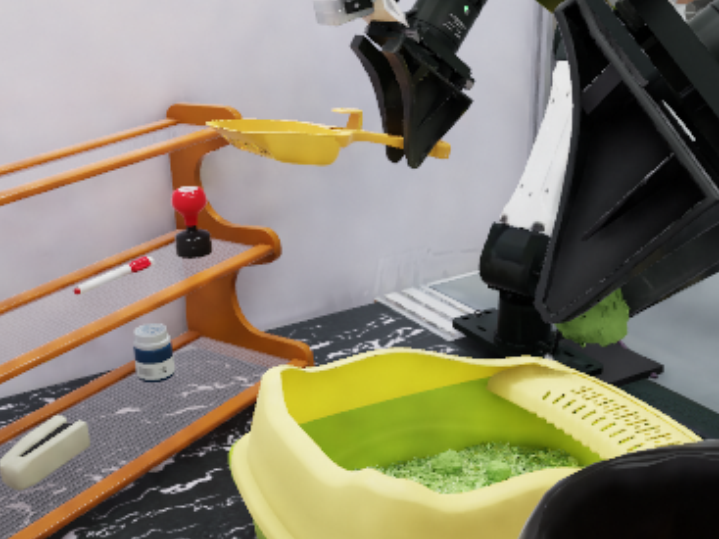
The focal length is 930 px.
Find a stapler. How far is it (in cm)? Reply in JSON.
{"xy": [30, 461], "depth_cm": 87.6}
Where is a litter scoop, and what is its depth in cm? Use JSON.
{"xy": [275, 138], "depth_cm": 77.3}
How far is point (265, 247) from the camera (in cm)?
104.8
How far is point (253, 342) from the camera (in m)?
1.129
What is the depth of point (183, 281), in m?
0.967
